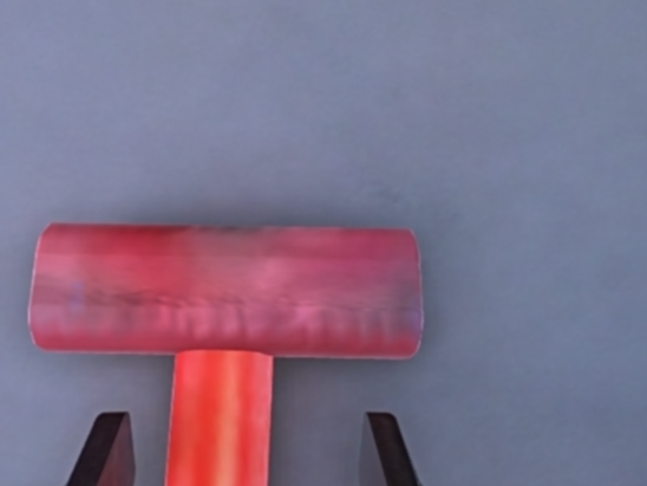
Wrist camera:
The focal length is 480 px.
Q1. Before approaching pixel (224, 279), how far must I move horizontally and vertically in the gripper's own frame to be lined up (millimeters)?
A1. left: 6; up: 36

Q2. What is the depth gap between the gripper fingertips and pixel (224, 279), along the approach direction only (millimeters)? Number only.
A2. 13

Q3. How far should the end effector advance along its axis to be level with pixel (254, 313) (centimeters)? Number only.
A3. 0.8

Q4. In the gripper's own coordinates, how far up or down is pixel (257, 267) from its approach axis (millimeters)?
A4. up: 39

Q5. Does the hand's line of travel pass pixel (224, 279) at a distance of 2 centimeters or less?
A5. No

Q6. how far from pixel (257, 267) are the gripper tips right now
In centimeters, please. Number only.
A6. 4.2

